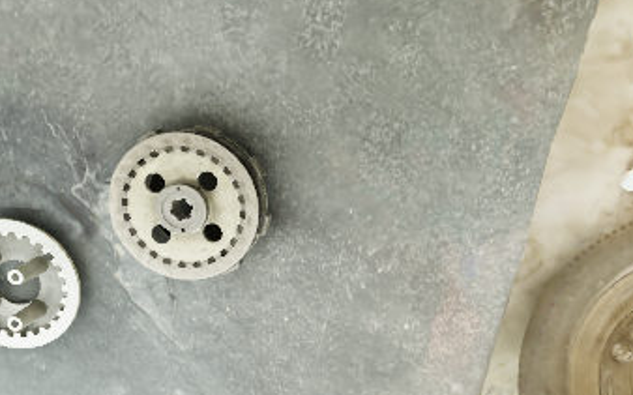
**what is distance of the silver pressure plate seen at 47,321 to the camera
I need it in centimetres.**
40.5

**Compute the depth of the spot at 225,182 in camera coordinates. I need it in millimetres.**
333

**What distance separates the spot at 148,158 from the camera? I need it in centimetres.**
33.6

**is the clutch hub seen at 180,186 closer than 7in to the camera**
no

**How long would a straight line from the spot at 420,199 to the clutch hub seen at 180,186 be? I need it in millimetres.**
176

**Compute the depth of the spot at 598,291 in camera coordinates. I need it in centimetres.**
52.9

